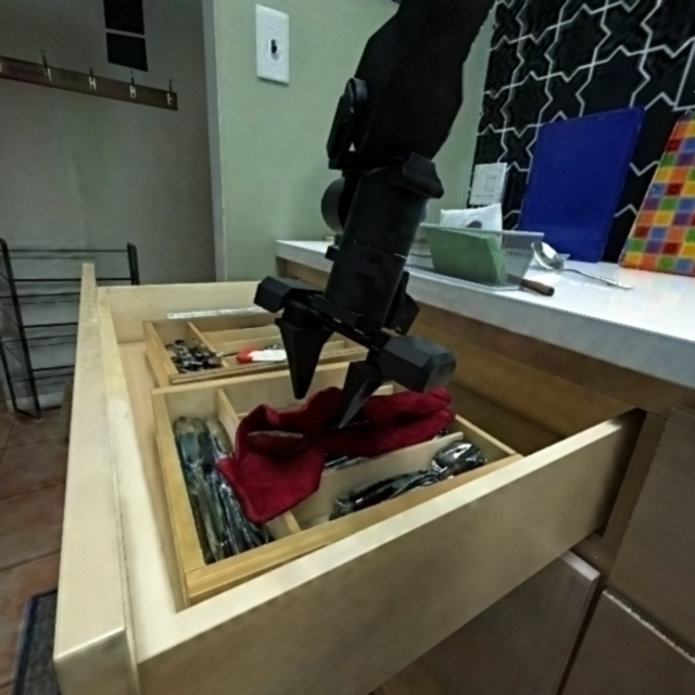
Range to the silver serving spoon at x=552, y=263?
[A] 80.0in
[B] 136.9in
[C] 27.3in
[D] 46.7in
C

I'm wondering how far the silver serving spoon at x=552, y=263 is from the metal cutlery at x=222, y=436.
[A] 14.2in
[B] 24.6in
B

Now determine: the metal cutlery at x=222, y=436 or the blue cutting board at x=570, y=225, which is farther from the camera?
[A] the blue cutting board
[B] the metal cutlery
A

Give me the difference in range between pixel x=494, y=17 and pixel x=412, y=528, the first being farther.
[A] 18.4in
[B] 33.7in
B

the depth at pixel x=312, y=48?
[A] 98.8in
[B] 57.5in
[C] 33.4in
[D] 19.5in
C

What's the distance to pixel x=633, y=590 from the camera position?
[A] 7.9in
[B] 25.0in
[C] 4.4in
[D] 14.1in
D

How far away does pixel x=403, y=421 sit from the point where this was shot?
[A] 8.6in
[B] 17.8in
B

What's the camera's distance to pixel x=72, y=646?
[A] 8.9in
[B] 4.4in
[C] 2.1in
B

